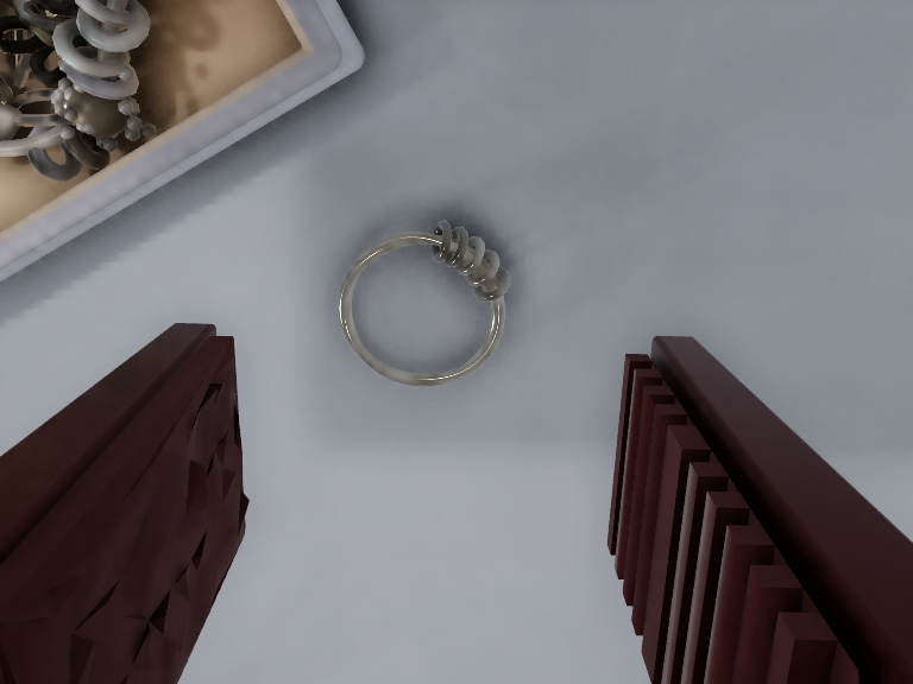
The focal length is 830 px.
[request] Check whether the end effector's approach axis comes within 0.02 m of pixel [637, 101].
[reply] No.
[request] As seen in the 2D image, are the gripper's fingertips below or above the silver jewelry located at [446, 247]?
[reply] In the 2D image, the gripper's fingertips are below the silver jewelry located at [446, 247].
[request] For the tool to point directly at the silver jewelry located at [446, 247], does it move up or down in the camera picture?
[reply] Up in the wrist-cam view.
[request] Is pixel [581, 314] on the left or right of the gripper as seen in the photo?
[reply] The answer is right.
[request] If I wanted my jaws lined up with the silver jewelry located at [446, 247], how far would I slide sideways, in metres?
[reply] About 0.001 m right, I think.
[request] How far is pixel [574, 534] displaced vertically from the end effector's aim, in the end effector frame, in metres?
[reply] Around 0.035 m down, I think.
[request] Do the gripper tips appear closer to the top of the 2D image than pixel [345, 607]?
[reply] Yes.
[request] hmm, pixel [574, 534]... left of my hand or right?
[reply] Right, that's it.
